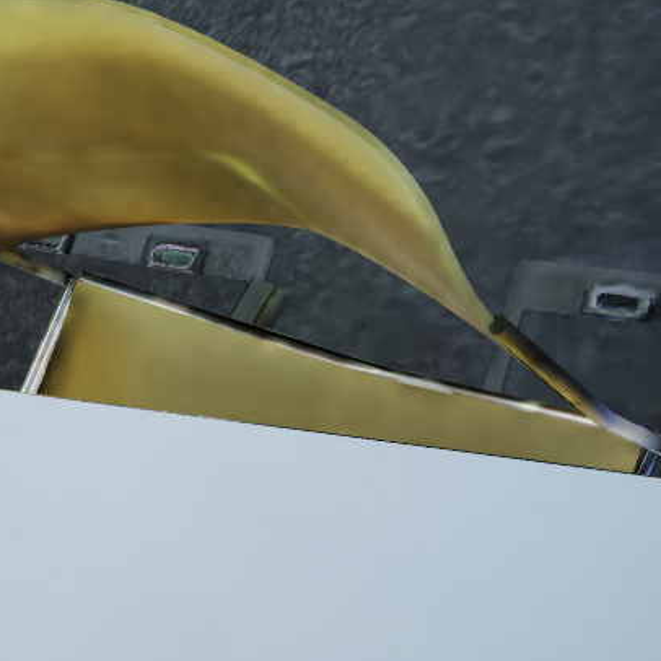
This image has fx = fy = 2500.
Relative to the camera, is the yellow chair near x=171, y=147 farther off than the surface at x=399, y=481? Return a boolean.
true
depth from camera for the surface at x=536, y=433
1.51m
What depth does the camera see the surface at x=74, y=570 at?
1.23m
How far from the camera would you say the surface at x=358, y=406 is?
1.60m
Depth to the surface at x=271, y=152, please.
1.37m
